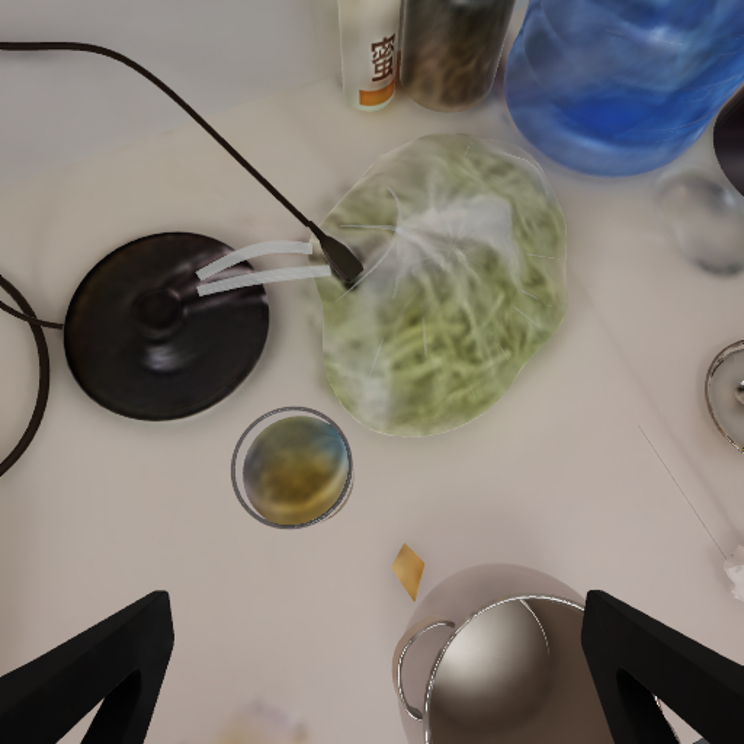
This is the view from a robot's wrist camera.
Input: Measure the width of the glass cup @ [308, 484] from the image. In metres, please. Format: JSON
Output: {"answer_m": 0.067}
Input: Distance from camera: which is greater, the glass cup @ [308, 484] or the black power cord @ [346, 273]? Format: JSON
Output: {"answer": "black power cord"}
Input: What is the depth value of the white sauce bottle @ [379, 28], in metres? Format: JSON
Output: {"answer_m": 0.372}
